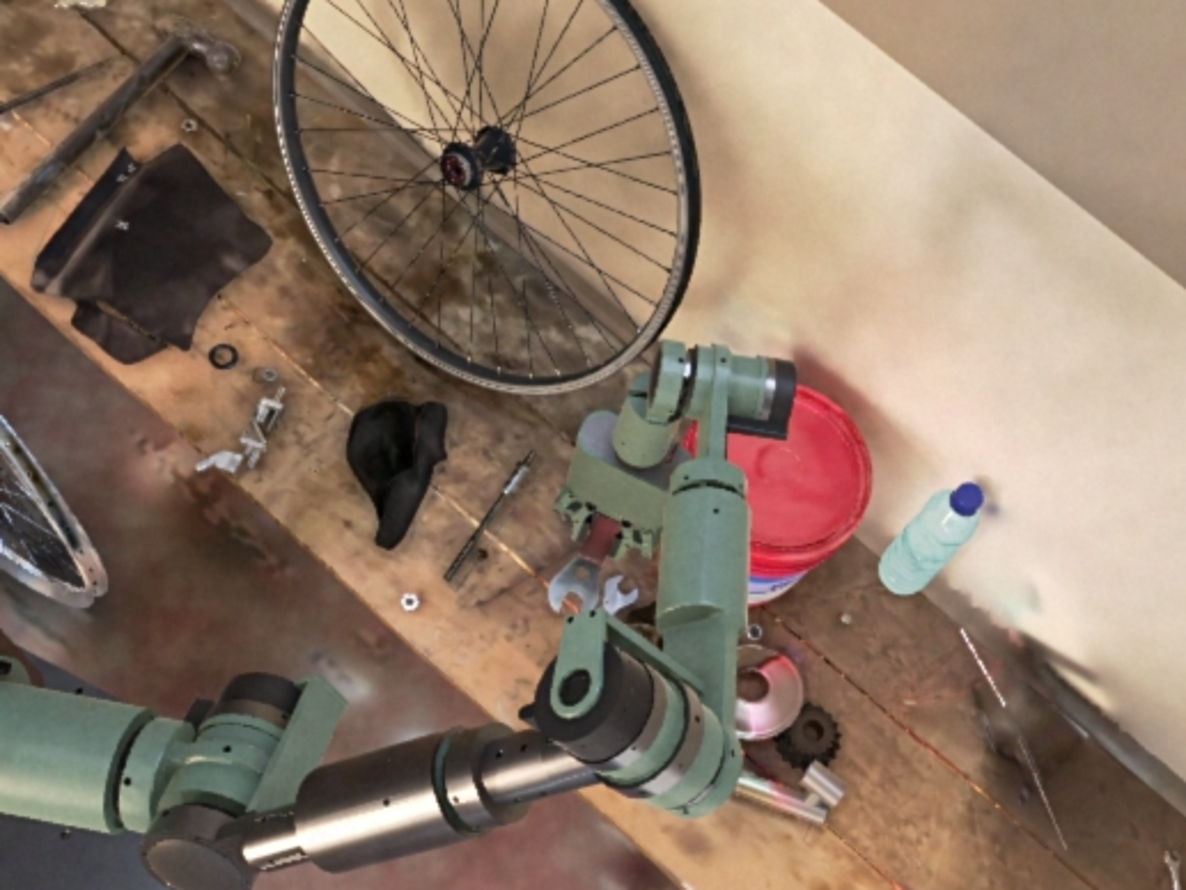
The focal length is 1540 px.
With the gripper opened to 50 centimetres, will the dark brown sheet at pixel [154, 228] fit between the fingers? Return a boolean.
true
